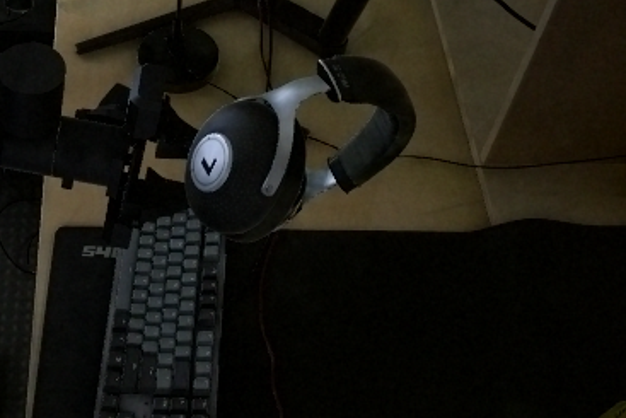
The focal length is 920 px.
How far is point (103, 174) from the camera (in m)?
0.82
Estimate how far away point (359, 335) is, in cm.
107.9
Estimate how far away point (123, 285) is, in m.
1.09
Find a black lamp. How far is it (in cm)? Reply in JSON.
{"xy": [205, 55], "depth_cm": 132.3}
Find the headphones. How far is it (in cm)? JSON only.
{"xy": [237, 145], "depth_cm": 66.9}
